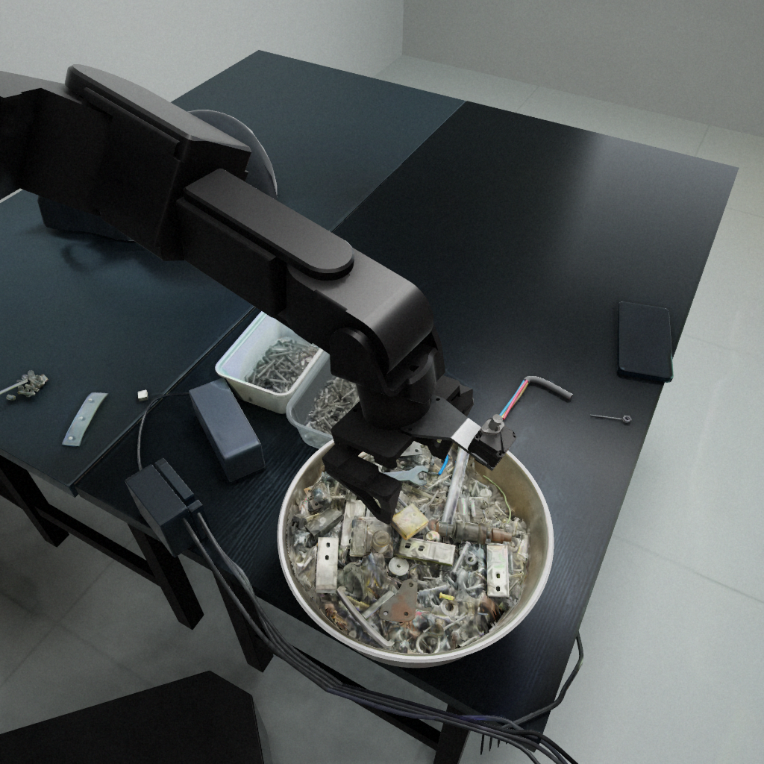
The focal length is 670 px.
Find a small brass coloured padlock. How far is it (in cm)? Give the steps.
Location: (406, 524)
Edges: (394, 528), (417, 507)
Apparent size = sqrt((417 - 394)^2 + (528 - 507)^2) = 31 px
True size ≈ 3.2 cm
Depth = focal length * true size / apparent size = 670 * 3.2 / 31 = 69.2 cm
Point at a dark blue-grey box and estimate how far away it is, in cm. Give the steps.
Location: (232, 432)
Edges: (205, 384), (250, 473)
Apparent size = sqrt((250 - 205)^2 + (473 - 384)^2) = 100 px
True size ≈ 13.4 cm
Depth = focal length * true size / apparent size = 670 * 13.4 / 100 = 89.8 cm
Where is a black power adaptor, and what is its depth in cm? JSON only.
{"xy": [157, 491], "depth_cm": 74.1}
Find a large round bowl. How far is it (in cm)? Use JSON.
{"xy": [535, 582], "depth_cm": 64.5}
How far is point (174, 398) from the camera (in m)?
0.928
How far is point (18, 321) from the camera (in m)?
1.031
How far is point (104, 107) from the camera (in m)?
0.535
